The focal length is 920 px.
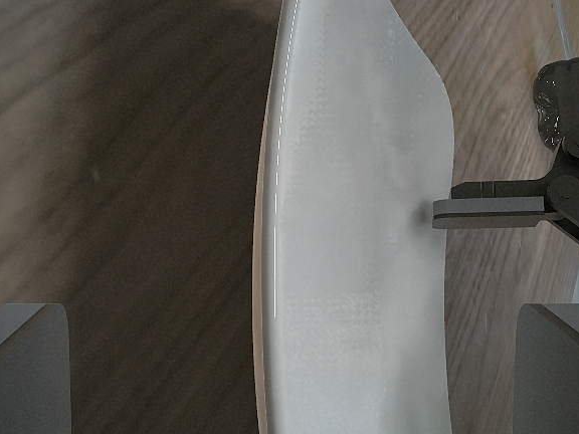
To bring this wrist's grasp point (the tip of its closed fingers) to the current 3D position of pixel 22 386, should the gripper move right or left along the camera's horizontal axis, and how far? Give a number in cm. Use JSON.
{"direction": "left", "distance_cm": 2.9}

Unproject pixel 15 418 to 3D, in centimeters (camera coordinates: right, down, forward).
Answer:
(-2.8, 2.1, 9.4)

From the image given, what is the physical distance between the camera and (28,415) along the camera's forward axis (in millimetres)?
99

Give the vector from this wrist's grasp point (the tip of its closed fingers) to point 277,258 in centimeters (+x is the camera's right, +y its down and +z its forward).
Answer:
(-0.2, -1.4, 3.8)

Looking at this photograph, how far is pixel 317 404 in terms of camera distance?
22.3 cm

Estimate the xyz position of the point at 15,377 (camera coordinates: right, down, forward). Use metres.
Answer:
(-0.028, 0.016, 0.094)

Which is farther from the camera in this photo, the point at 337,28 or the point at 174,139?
the point at 337,28

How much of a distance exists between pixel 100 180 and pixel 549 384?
117mm

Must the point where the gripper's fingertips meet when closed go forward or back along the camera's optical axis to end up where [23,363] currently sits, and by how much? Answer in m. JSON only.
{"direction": "back", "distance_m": 0.019}

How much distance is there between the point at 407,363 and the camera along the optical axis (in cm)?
32.6

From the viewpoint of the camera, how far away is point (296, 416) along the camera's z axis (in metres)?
0.204

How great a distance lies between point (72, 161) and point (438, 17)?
0.265 metres

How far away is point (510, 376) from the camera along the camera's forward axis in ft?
1.466

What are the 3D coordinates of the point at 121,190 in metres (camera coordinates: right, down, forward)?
(-0.037, -0.006, 0.201)

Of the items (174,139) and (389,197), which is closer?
(174,139)

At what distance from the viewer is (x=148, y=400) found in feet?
0.658

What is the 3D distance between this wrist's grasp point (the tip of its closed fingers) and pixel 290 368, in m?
0.087

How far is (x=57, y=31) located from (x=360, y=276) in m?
0.128

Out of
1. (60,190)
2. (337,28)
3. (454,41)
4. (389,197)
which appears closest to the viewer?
(60,190)

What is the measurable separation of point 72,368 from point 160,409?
0.030 meters

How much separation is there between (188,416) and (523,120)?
1.214 feet

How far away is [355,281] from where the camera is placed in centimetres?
27.3

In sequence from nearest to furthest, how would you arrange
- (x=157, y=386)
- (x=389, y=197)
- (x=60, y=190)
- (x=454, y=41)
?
(x=60, y=190)
(x=157, y=386)
(x=389, y=197)
(x=454, y=41)

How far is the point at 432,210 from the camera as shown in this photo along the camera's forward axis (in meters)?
0.330

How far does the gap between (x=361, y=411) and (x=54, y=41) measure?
5.54 inches

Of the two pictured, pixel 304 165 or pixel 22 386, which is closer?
pixel 22 386

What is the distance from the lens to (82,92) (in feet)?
0.635
